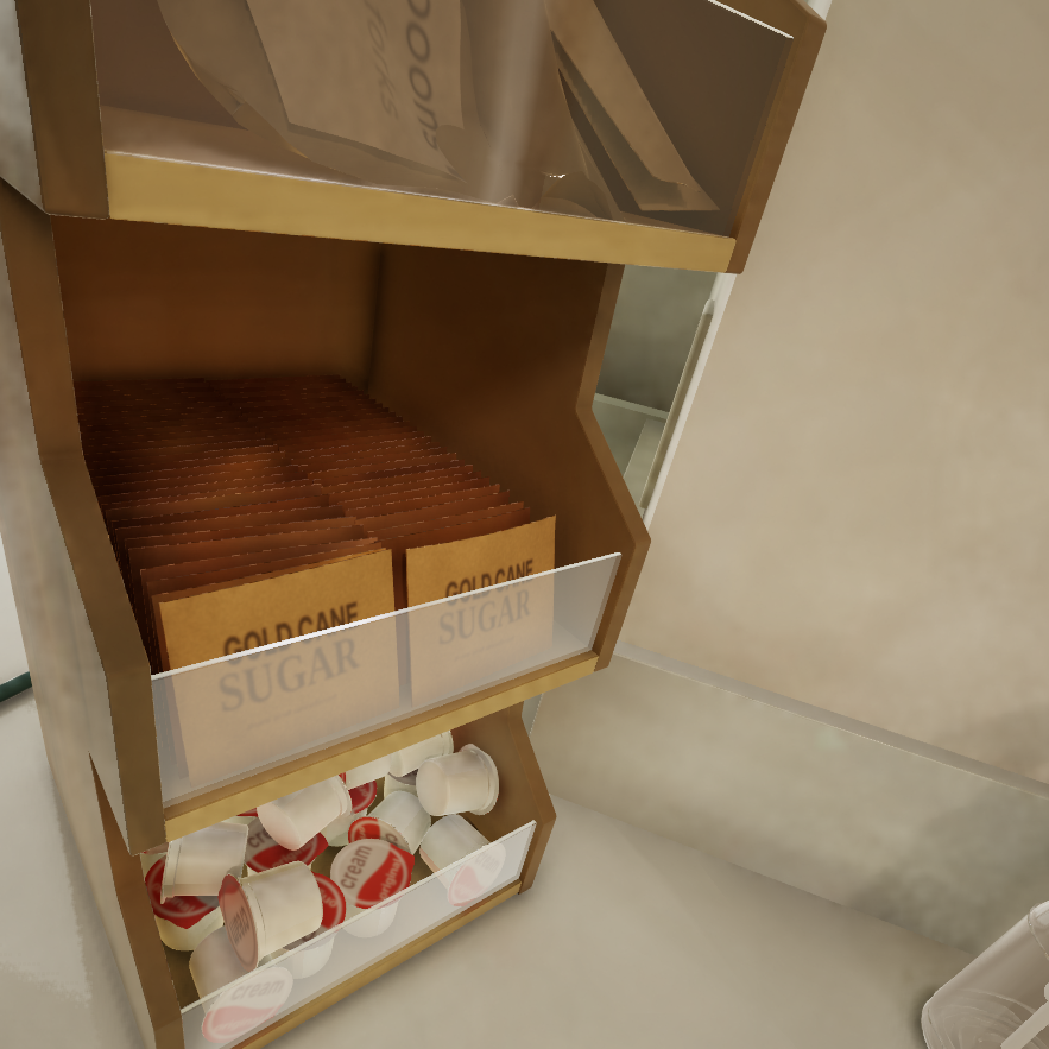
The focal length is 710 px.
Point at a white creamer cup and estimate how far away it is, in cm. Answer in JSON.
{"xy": [256, 914], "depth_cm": 23.4}
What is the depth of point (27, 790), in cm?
33.0
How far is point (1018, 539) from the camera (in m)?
0.267
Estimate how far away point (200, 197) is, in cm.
10.5
